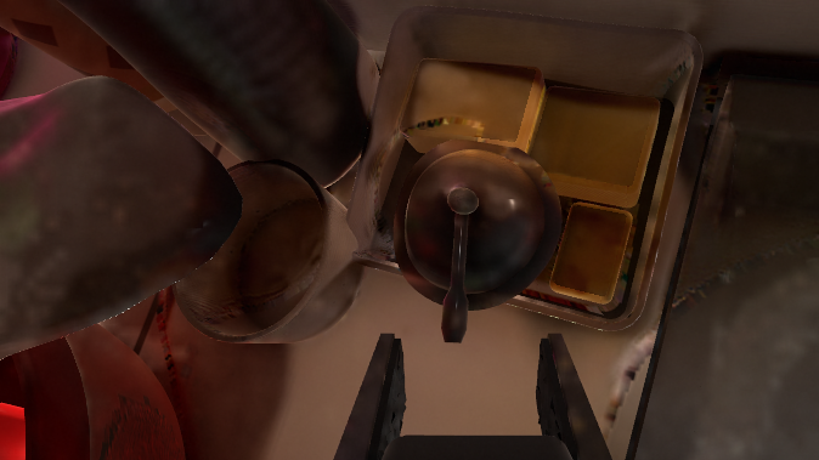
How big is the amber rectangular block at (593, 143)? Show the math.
Physical size: about 4.4 cm
Edge pixels: (533, 132), (649, 154)
Size in pixels = sqrt((649 - 533)^2 + (154 - 132)^2) = 118 px
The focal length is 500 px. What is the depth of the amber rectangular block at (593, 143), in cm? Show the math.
Depth = focal length * physical size / size in pixels = 500 * 4.4 / 118 = 18.6 cm
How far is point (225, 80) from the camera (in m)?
0.173
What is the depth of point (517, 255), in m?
0.182
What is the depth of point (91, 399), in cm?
14.8
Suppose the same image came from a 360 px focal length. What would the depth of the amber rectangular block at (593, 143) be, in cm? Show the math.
Depth = focal length * physical size / size in pixels = 360 * 4.4 / 118 = 13.4 cm
